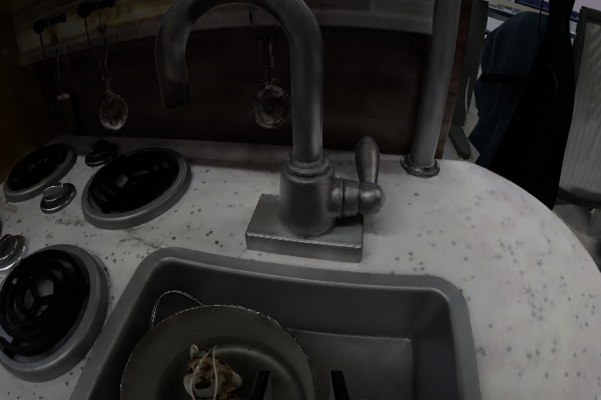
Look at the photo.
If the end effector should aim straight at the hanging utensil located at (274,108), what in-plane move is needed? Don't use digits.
Twenty-seven millimetres left, one hundred ninety-three millimetres up

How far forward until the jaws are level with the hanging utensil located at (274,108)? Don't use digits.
One hundred twenty millimetres

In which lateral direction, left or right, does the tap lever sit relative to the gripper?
Right

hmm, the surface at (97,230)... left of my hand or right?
Left

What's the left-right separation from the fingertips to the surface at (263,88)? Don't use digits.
Thirty-five millimetres left

